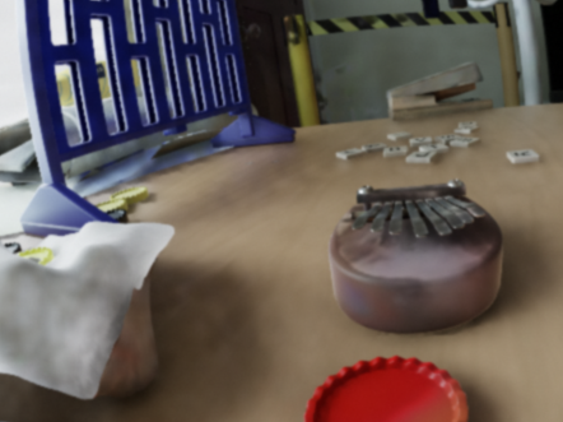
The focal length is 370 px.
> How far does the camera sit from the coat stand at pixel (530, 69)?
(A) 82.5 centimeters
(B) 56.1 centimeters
(B)
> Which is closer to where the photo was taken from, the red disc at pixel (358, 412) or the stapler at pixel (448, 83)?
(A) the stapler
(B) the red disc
(B)
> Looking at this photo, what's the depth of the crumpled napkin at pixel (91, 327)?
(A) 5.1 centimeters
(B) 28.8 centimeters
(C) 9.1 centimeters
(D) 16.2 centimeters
(C)
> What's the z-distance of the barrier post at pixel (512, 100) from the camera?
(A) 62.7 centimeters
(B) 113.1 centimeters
(B)
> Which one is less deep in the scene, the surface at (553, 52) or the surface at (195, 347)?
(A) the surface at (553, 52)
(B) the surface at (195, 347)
(B)
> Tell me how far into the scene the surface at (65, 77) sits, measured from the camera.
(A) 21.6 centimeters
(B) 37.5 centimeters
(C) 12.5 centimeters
(B)
